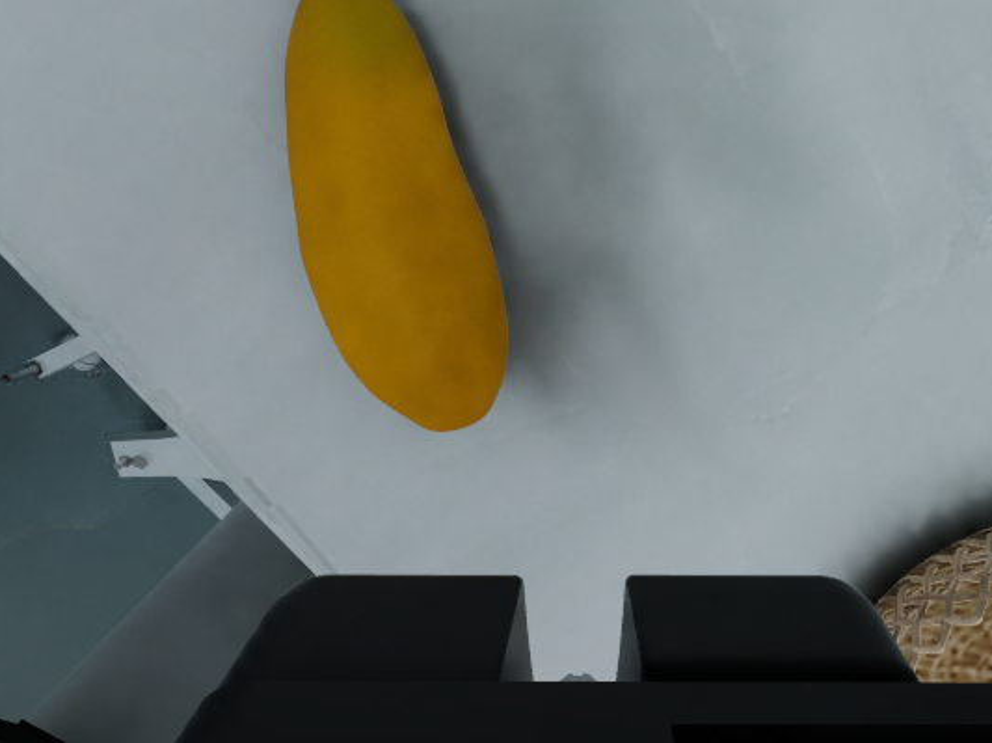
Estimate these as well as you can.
fingertip distance (the yellow elongated fruit at pixel 386,285): 4.6 inches
the point at 460,405 in-plane TCP correction: left 1.5 inches, then up 1.8 inches
nearer jaws the point at 140,684 vs the point at 363,140: the point at 363,140
